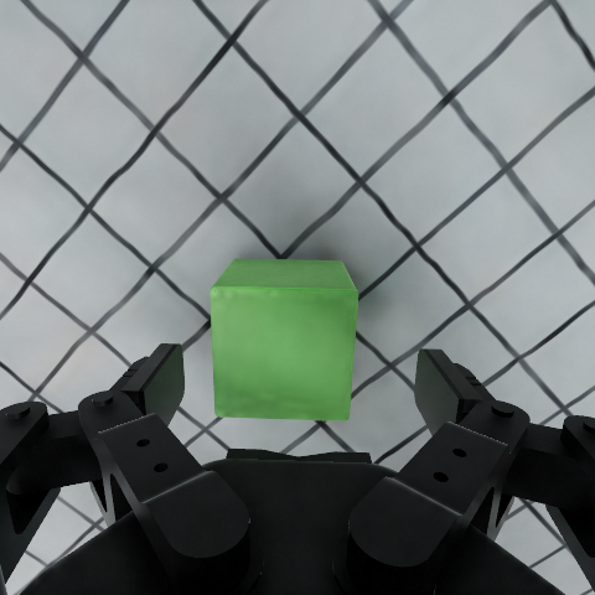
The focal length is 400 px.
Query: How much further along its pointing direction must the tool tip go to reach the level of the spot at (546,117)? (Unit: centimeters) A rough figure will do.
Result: I'd say 4 cm.
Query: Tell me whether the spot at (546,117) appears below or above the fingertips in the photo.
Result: The spot at (546,117) appears above the fingertips in the photo.
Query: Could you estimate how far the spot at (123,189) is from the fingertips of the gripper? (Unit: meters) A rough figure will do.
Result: About 0.11 m from the spot at (123,189).
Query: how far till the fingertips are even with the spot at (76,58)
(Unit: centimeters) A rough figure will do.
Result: 4 cm in the pointing direction.
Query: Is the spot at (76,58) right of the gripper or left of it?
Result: Left, I think.
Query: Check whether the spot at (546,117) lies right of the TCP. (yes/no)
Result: yes
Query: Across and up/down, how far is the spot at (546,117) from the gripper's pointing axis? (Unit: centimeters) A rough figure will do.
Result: It's 10 cm to the right and 9 cm up in the gripper's frame.
